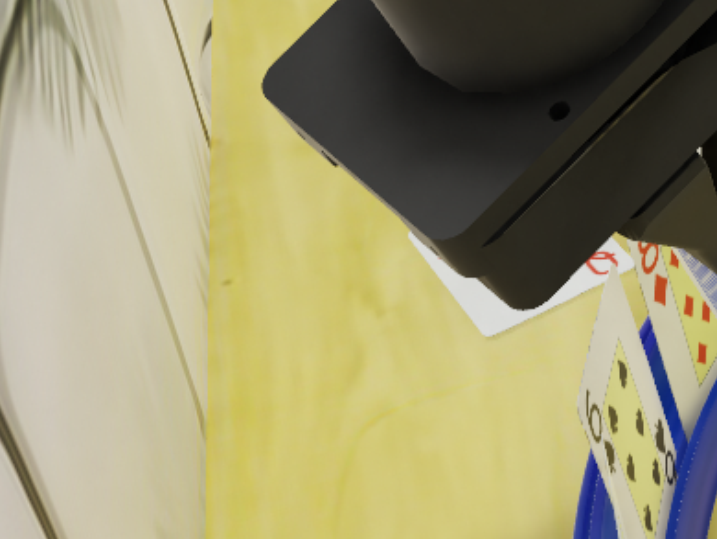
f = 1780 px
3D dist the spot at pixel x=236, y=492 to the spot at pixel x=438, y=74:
13.1 in
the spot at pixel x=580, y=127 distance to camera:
11.8 in
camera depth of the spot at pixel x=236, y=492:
24.6 in
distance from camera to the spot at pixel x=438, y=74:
12.5 in
